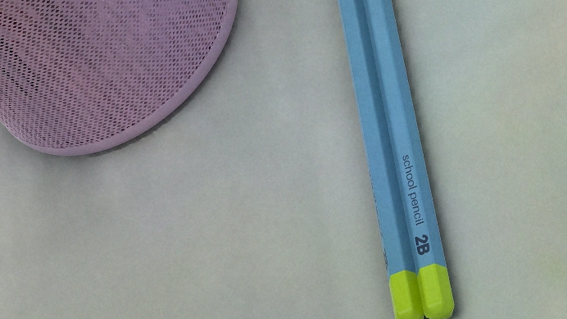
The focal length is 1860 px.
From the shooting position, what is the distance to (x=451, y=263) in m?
0.430

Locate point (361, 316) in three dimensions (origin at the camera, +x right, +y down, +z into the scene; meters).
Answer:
(0.018, 0.037, 0.434)

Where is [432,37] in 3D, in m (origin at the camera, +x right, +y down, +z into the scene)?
(0.038, -0.031, 0.471)

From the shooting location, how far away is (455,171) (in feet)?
1.456

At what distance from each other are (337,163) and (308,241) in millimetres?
22

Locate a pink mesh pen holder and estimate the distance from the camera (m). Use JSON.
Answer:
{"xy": [135, 32], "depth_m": 0.478}

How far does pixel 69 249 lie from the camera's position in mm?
492

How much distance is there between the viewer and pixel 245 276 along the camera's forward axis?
458 mm

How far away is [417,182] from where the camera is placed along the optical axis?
43.9cm

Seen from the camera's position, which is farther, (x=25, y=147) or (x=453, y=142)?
(x=25, y=147)

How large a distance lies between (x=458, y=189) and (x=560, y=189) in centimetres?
2.6

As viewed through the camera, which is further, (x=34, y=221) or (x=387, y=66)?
(x=34, y=221)

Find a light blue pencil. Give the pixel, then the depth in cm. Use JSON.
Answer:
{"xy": [351, 5], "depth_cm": 48.1}

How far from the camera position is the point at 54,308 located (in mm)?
483

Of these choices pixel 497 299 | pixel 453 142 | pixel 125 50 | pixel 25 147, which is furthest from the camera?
pixel 25 147

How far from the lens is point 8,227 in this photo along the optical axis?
508 mm

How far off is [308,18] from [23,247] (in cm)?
9.9

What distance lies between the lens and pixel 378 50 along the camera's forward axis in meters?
0.467

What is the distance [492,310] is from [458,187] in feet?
0.119
